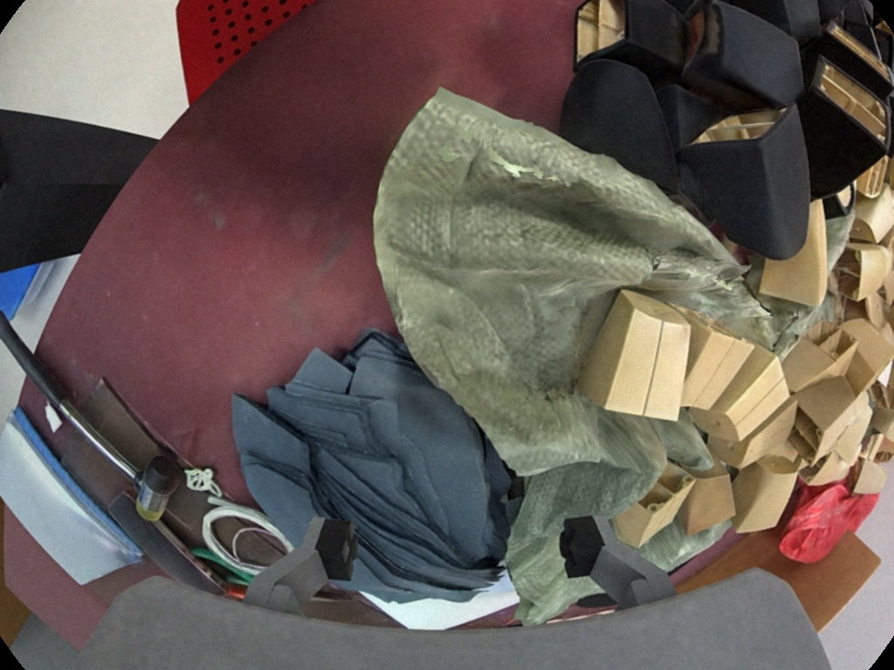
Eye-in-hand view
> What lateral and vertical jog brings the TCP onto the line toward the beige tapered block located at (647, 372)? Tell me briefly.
0.112 m right and 0.024 m up.
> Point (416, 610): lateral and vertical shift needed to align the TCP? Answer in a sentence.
That's 0.037 m left and 0.271 m down.
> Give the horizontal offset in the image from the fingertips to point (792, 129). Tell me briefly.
Looks like 0.167 m right.
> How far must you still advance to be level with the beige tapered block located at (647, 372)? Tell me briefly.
Roughly 0.084 m.
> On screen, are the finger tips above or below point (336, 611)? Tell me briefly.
In the picture, the finger tips are above point (336, 611).
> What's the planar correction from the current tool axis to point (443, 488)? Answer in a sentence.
Go 0.007 m left and 0.061 m down.
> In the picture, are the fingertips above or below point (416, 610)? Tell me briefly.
The fingertips appear above point (416, 610) in the picture.
